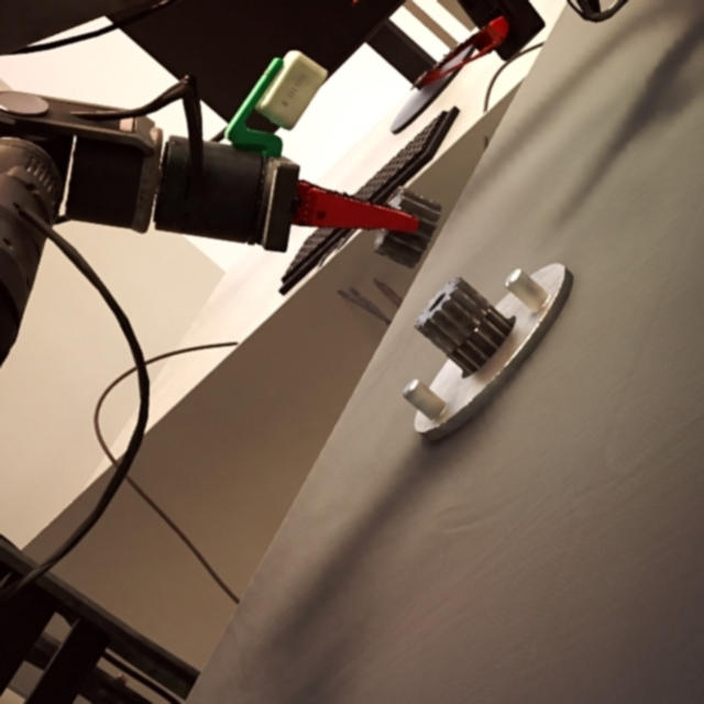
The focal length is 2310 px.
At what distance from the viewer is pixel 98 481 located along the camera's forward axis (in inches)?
122.40

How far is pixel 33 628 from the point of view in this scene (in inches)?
71.10

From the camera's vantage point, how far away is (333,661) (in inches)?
49.61

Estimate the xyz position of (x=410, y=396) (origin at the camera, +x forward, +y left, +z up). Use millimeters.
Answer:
(1416, -36, -27)

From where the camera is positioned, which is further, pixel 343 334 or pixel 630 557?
pixel 343 334

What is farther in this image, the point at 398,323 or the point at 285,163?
the point at 398,323

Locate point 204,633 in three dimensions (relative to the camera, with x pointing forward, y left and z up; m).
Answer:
(3.284, 0.210, -0.399)

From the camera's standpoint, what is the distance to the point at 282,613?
143.0 cm

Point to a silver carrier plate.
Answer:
(451, 391)

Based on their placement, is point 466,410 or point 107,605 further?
point 107,605

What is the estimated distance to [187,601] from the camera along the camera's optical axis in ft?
10.642

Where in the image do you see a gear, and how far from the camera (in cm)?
(452, 305), 141.6 cm

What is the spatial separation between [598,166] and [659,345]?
424 mm

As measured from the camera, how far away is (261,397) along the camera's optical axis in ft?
9.685

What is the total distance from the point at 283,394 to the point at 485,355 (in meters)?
1.530

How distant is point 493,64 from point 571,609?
2.321 meters

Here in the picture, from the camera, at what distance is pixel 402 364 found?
1.655 meters

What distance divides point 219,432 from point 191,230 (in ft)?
5.431

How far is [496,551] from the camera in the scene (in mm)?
1160
